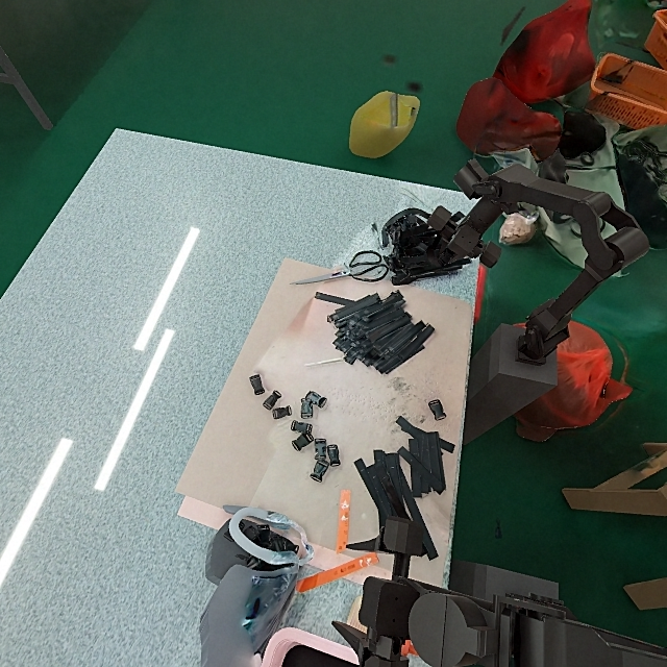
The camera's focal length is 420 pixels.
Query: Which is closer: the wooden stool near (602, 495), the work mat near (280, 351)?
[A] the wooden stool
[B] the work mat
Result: [B]
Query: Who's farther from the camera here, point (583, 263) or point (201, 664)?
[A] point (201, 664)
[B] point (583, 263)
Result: [B]
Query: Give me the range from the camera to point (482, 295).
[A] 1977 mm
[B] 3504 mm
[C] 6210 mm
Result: [A]
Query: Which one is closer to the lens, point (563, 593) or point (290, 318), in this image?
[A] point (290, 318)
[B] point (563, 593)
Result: [A]
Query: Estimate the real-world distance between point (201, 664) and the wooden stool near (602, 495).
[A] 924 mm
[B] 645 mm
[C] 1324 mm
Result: [C]
